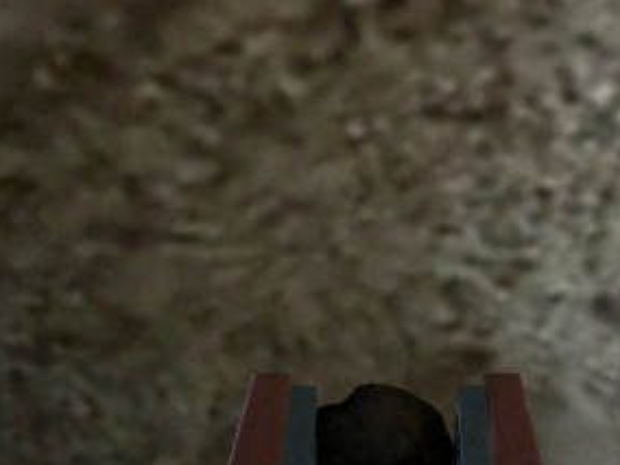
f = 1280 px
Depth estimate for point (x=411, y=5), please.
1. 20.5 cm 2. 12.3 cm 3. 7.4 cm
1. 20.5 cm

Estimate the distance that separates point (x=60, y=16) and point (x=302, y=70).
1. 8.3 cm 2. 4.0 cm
2. 4.0 cm

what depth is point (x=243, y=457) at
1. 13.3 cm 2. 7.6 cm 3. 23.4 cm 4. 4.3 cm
1. 13.3 cm

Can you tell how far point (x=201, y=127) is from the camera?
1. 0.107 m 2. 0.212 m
2. 0.212 m

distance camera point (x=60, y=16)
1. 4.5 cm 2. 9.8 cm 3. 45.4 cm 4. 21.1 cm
4. 21.1 cm

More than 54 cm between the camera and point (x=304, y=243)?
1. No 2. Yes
1. No

